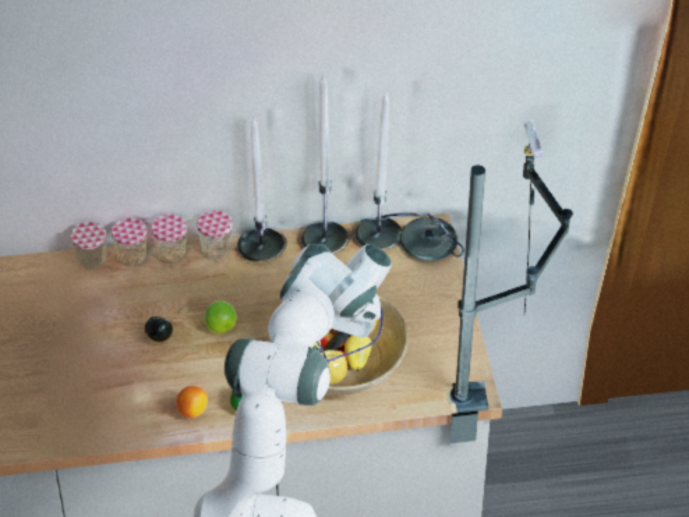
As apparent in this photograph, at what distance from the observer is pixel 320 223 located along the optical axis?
190.35 inches

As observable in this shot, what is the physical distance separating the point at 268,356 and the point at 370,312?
539 mm

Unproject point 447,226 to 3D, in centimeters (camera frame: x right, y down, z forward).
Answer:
(25.8, -8.1, 481.1)

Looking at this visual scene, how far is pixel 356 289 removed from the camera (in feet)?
13.728

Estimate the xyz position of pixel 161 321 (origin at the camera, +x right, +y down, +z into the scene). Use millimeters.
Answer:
(-435, 149, 4534)

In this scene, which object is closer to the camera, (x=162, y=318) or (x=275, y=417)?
(x=275, y=417)

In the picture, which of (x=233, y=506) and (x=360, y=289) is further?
(x=360, y=289)

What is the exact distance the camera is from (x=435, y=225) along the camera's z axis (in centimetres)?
481.4

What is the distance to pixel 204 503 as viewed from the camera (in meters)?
3.938

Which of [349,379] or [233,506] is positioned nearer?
[233,506]

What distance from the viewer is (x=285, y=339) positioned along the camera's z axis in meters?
3.882

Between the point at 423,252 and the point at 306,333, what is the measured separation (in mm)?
921

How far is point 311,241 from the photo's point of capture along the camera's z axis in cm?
479.0

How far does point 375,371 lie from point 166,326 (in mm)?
511

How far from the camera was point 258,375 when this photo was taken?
151.34 inches

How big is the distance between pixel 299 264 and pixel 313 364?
34.9cm

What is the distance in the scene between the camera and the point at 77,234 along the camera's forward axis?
468.6 centimetres
